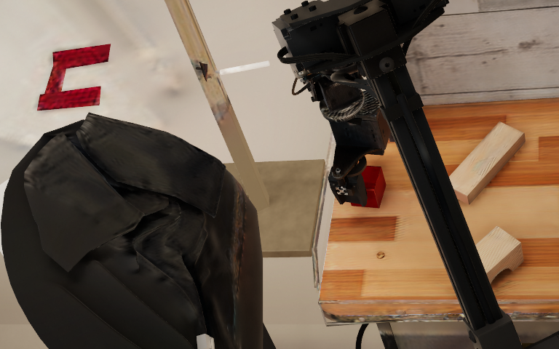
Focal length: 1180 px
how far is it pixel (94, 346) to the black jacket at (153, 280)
Roughly 8.5 cm
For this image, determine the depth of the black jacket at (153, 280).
Roughly 114.1 cm
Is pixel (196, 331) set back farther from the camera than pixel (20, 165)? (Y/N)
N
